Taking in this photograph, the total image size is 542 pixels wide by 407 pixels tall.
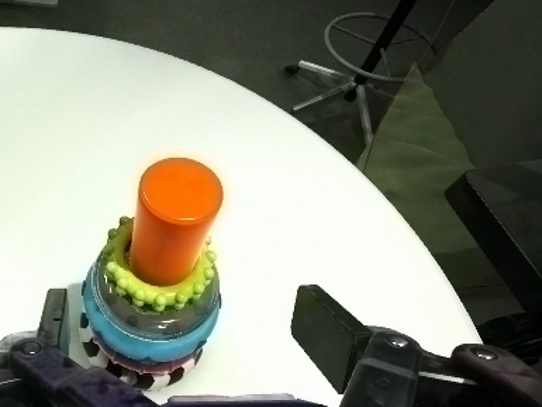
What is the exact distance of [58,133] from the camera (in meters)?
0.443

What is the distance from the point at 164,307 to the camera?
9.24 inches

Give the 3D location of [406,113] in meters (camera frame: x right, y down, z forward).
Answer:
(0.361, -0.270, 1.727)

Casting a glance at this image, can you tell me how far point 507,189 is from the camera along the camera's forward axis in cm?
66.4

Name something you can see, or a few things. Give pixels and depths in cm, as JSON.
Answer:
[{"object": "green ring", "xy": [124, 235], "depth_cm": 24.5}]

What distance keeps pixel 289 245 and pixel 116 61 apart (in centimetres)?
31.9

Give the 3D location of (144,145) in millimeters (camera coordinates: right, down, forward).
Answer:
(-144, -65, 472)

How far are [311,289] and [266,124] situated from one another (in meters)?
0.404

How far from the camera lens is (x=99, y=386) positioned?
0.265 feet

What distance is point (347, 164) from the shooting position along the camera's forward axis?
0.548 meters

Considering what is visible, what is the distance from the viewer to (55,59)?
512 millimetres

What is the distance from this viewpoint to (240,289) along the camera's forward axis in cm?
40.4

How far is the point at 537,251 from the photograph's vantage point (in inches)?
24.10
